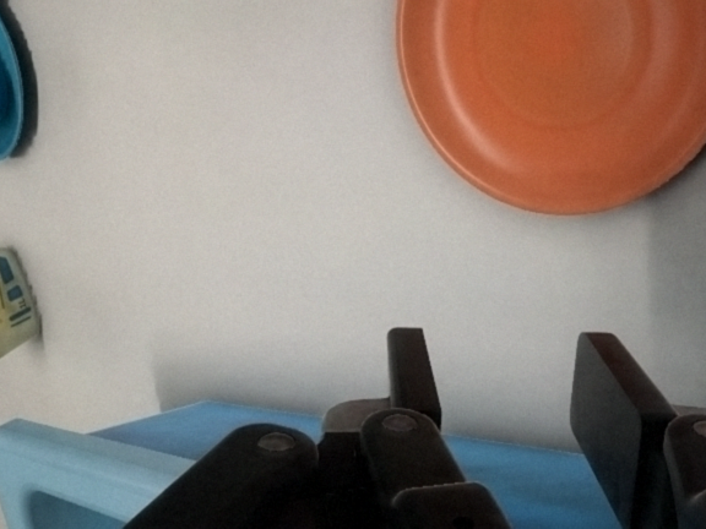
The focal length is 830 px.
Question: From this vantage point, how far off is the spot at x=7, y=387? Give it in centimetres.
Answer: 55.8 centimetres from the camera.

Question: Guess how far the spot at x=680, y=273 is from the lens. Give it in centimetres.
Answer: Depth: 23.8 centimetres.

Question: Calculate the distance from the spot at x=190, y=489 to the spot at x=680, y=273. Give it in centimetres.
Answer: Somewhere around 17.5 centimetres.

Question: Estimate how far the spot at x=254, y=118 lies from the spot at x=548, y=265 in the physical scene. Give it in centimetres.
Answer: roughly 13.1 centimetres

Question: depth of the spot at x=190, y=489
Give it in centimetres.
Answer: I'd estimate 10.6 centimetres.

